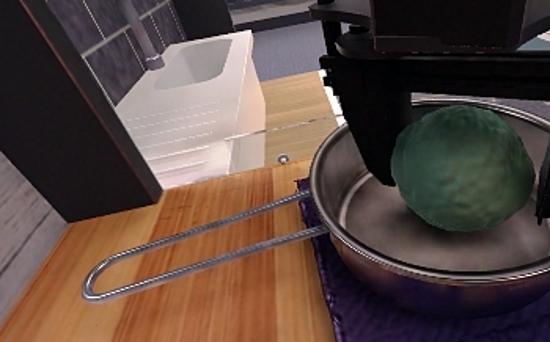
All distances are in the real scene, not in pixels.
What's the spatial distance between the point at column 162, row 223 and the point at column 406, row 118? Round it. -> Around 5 in
Find the real distance, not the image one, between the point at column 341, row 41 and the point at column 161, row 231. Round it. -> Around 5 in
From the viewpoint of this shot, is the point at column 161, row 231 under 16 in away? -> Yes
Say whether the point at column 406, row 118 sits closer to the lens than the point at column 162, row 223 does. -> Yes
is the point at column 421, row 25 more distant from the lens than the point at column 459, row 130 -> No
The point at column 341, row 41 — depth? Round it. -> Around 4 in
depth of the point at column 282, row 275
Round it. -> Around 5 in
